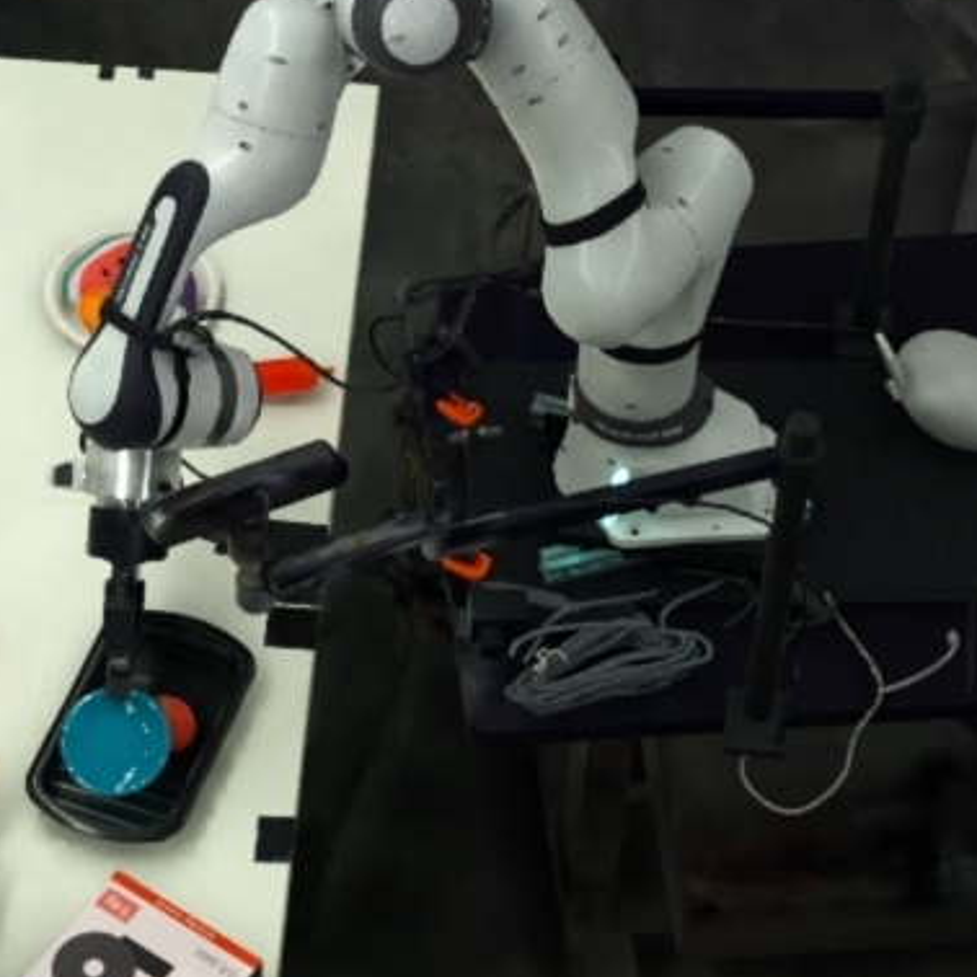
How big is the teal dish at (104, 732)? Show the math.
Actual span: about 10.0 cm
Edge pixels: (60, 741), (169, 741)
Span in pixels = 169 - 60 = 109 px
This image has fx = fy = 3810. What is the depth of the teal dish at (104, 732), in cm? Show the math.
Distance = focal length * actual span / span in pixels = 3810 * 10.0 / 109 = 349.5 cm
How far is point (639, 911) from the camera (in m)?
4.203
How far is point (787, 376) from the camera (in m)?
3.833
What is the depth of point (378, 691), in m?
4.504
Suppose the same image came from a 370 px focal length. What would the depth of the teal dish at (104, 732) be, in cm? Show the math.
Distance = focal length * actual span / span in pixels = 370 * 10.0 / 109 = 33.9 cm
